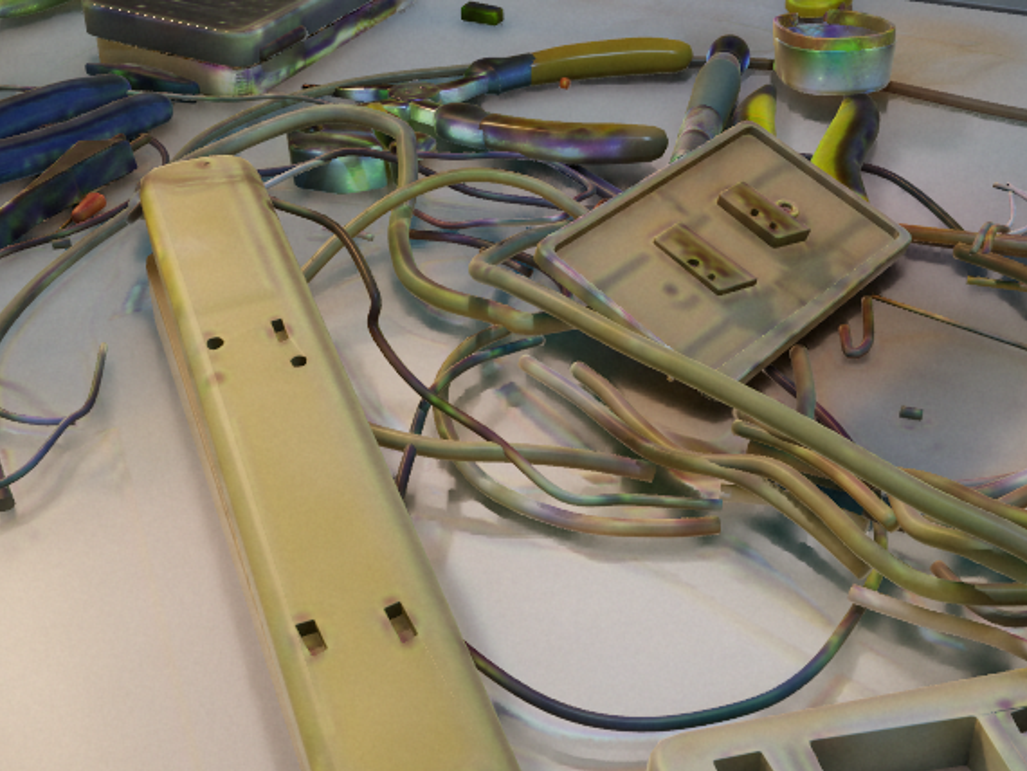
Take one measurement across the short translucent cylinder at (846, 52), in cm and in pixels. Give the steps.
True size ~ 4.7 cm
Endpoints: (775, 52), (895, 52)
Size in pixels = 895 - 775 = 120 px
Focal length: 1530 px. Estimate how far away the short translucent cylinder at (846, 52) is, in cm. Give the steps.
Distance from the camera = focal length * true size / size in pixels = 1530 * 4.7 / 120 = 59.9 cm
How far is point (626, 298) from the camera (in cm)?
43.9
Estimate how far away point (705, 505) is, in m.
0.382
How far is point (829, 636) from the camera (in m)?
0.354
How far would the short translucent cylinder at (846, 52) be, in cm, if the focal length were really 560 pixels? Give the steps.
Distance from the camera = focal length * true size / size in pixels = 560 * 4.7 / 120 = 21.9 cm
